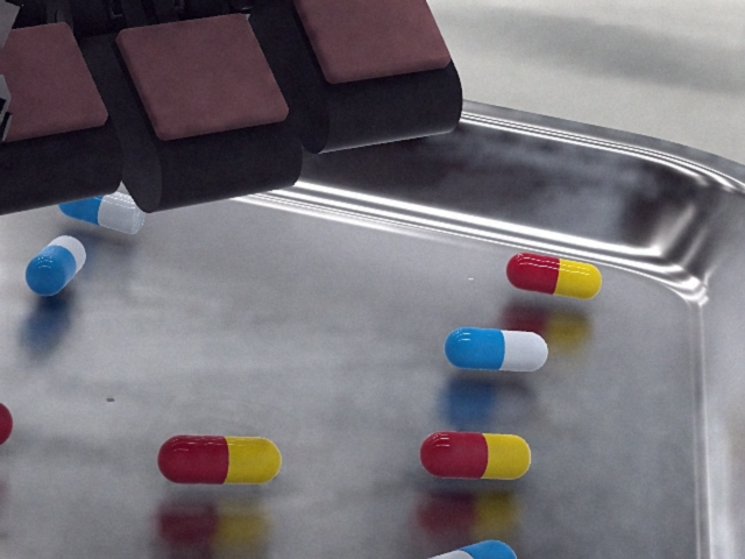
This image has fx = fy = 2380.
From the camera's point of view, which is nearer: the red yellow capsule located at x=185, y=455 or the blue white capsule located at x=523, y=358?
The red yellow capsule
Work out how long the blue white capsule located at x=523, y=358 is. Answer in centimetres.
2.0 cm
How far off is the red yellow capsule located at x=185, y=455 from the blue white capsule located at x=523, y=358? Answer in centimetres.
9.1 cm
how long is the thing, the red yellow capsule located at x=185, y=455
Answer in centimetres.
1.9 cm
